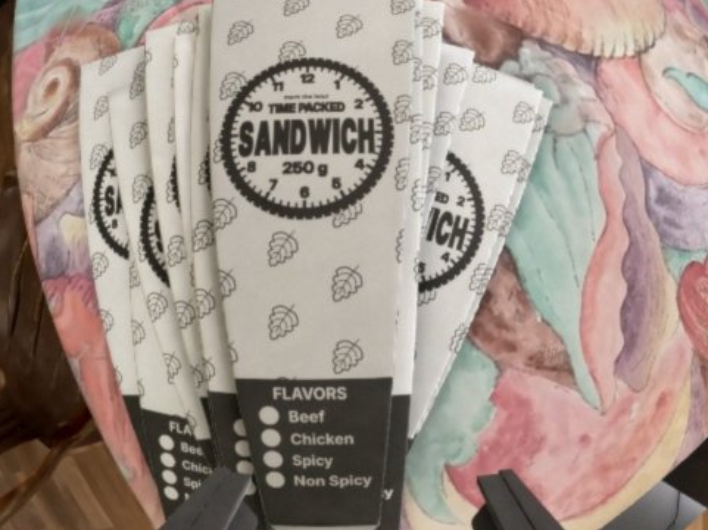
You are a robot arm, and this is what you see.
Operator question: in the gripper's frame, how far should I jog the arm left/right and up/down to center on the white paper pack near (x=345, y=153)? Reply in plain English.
In the gripper's frame, pointing the fingers straight at the white paper pack near (x=345, y=153) calls for a shift of 0.9 centimeters to the left and 12.8 centimeters up.
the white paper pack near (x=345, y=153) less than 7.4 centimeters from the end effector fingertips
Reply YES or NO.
NO.
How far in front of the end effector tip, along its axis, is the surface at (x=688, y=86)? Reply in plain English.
Looks like 10.0 centimeters.
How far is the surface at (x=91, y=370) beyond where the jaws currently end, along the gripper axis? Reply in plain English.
Approx. 6.3 centimeters.
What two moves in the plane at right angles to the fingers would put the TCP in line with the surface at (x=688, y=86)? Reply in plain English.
I'd say 25.7 centimeters to the right and 21.8 centimeters up.
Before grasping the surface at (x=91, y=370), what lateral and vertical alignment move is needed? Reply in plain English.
Move 16.1 centimeters to the left and 1.5 centimeters up to align with the surface at (x=91, y=370).
